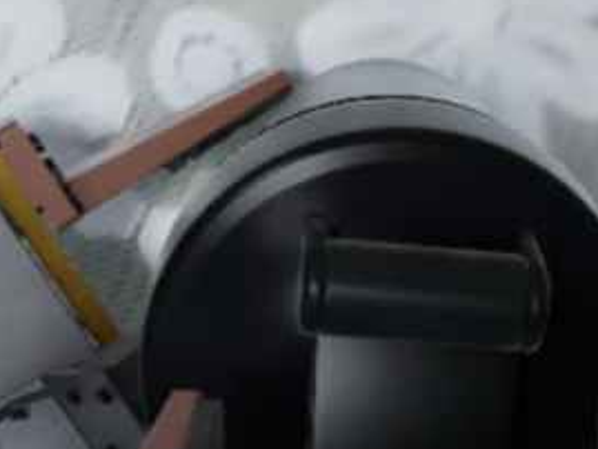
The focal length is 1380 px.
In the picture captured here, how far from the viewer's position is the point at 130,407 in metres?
0.299

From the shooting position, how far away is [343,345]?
0.215 metres

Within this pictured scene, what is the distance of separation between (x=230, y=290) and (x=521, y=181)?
0.052 meters

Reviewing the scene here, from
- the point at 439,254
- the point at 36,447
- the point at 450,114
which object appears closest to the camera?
the point at 439,254

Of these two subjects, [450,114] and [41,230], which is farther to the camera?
[41,230]

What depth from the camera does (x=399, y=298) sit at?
209 mm

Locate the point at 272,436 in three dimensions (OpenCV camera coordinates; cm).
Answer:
(-0.5, 3.6, 23.3)

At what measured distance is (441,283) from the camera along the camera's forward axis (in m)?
0.210

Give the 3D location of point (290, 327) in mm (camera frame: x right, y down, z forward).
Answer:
(-1, 17, 227)

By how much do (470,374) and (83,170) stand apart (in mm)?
150

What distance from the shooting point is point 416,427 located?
21.5 centimetres

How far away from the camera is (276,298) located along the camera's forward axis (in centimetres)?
22.7

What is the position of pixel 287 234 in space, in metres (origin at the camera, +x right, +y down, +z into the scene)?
(-0.002, 0.002, 0.227)

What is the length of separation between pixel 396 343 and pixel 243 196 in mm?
37

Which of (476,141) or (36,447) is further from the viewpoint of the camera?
(36,447)

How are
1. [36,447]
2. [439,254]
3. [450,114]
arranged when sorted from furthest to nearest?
[36,447], [450,114], [439,254]

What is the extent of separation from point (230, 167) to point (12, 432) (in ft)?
0.380

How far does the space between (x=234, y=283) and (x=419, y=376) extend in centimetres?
3.6

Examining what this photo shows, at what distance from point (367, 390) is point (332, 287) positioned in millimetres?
18

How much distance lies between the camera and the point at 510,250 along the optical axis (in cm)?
22.6

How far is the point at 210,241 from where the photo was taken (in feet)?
0.761

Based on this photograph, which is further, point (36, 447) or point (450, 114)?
point (36, 447)

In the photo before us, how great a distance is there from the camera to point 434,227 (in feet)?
0.737
